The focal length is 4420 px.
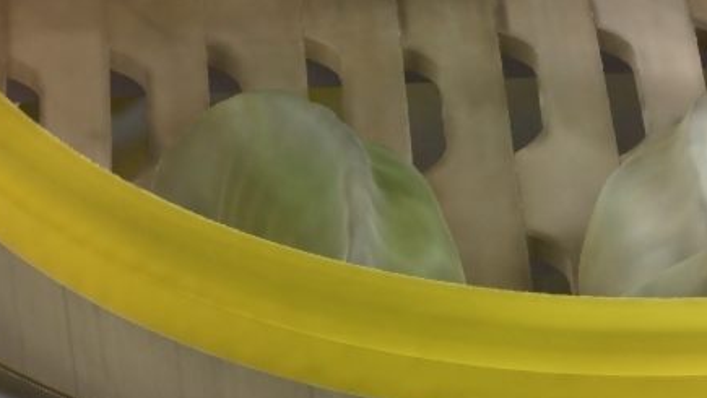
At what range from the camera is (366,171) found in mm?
549

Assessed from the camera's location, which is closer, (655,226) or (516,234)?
(655,226)

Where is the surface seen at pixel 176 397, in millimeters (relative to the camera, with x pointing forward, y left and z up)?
(535, 21, -24)

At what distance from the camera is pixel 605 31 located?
2.058 feet

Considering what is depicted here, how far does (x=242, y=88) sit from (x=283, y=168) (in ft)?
0.19

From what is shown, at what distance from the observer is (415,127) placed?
68.0 centimetres

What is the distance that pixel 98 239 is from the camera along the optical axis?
529 mm

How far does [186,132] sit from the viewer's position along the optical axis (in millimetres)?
580

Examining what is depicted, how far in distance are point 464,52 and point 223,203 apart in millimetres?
63

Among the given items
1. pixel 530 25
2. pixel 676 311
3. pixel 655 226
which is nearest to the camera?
pixel 676 311

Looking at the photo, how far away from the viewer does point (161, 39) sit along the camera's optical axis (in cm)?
62.8

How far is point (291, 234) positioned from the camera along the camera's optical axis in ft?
1.83

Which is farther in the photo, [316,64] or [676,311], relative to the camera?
[316,64]

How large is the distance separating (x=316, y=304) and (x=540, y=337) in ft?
0.09

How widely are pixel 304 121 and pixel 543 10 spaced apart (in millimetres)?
83

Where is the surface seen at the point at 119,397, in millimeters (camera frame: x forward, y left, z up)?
(543, 29, -24)

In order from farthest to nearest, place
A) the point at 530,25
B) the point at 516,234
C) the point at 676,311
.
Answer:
the point at 530,25 → the point at 516,234 → the point at 676,311

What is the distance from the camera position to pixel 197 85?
619 millimetres

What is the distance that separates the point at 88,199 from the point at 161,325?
0.02m

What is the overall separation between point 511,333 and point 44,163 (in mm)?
64

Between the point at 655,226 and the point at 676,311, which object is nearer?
the point at 676,311

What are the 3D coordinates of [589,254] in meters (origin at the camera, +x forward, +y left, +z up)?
(0.567, -0.030, -0.007)

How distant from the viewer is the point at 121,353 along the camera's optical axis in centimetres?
53.7
